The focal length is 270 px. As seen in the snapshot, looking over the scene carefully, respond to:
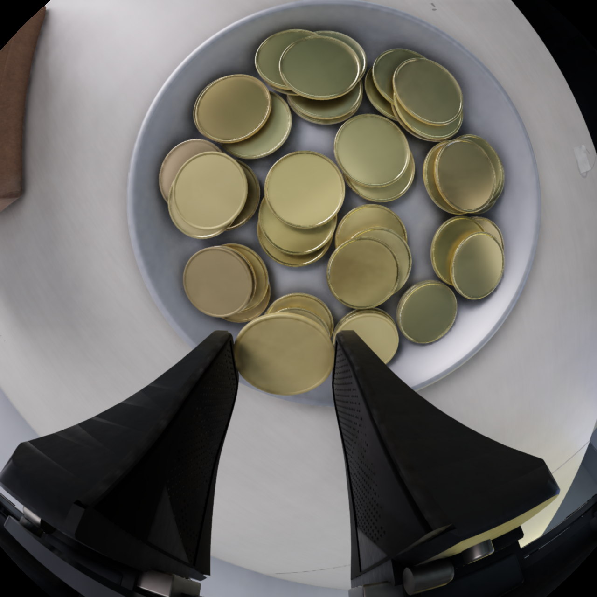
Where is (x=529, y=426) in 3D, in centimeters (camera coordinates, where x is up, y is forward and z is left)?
(-12.3, 16.7, -22.1)

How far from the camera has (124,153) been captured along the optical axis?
0.106m

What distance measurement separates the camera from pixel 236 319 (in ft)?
0.428

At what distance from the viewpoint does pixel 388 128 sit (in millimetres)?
95

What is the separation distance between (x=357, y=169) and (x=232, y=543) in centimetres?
46.3

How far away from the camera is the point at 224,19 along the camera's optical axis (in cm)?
7.9

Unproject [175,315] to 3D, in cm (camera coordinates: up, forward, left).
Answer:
(-0.8, 11.8, 5.9)

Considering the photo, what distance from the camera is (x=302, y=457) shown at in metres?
0.174

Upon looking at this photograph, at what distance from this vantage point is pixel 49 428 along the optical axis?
204mm

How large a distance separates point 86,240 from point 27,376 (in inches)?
8.25

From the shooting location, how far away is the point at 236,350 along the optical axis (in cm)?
8.5

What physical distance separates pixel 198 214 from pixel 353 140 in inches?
2.85

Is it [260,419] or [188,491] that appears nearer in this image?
[188,491]

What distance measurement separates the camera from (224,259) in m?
0.114

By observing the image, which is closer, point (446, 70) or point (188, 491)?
point (188, 491)

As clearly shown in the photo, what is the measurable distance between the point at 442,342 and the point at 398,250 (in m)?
0.058

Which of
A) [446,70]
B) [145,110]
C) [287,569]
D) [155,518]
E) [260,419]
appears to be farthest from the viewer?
[287,569]

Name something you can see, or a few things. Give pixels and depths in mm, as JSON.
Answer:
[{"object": "gold coin", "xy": [302, 342], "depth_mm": 83}]
